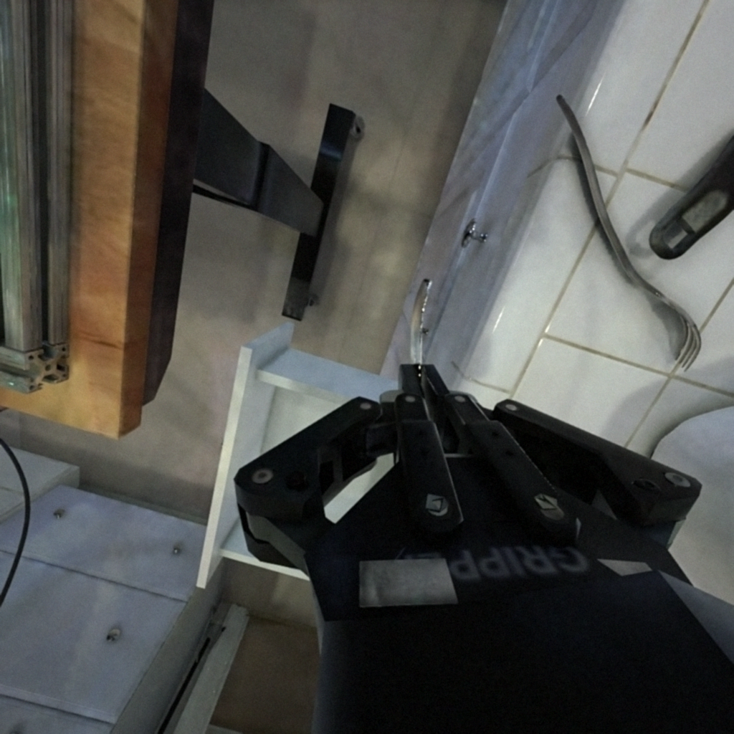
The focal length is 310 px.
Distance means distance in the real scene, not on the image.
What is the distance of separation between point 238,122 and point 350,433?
1.536 ft

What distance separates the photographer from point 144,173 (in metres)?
0.248

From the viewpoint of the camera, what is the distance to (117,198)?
247 millimetres

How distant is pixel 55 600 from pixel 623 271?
1590mm

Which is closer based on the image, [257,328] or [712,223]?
[712,223]

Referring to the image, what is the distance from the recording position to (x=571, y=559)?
6.3 centimetres

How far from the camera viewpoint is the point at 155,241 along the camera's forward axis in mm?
283

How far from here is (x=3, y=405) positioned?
0.311m

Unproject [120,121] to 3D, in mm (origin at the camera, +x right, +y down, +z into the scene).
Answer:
(-183, -182, 230)

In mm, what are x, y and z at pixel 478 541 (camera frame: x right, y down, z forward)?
(24, 38, 67)

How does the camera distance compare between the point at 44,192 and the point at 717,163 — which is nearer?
the point at 717,163

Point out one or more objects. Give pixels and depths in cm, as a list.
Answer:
- silver spoon [423, 286]: 14.9 cm
- dark utensil [707, 211]: 18.0 cm

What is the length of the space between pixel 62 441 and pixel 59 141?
5.562ft

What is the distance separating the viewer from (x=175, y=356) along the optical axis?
123.5 cm

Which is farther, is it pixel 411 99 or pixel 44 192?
pixel 411 99

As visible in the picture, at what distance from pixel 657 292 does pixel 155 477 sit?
1.764 metres

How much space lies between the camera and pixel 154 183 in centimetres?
26.1

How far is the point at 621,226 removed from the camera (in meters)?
0.205
